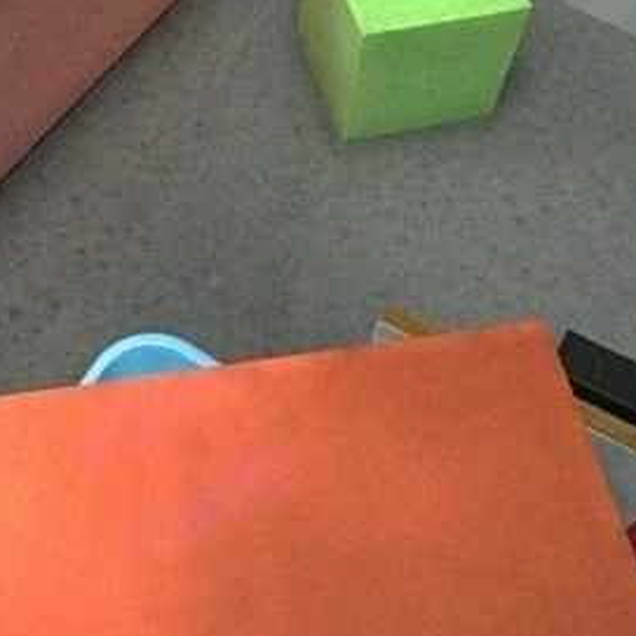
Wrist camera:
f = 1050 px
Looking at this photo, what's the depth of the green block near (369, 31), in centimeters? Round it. 34 cm.
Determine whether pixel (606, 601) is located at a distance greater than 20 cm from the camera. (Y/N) N.
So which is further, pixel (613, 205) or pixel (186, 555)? Pixel (613, 205).
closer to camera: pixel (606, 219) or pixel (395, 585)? Pixel (395, 585).
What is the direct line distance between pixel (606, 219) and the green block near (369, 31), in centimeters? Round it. 11 cm.
